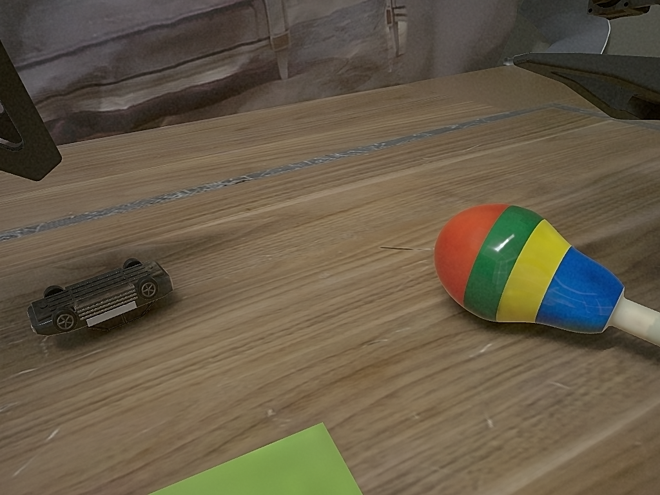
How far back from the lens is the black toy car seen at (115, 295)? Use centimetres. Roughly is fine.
26 centimeters
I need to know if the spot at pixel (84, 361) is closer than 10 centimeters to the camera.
no
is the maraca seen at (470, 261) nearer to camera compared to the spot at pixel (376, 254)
yes
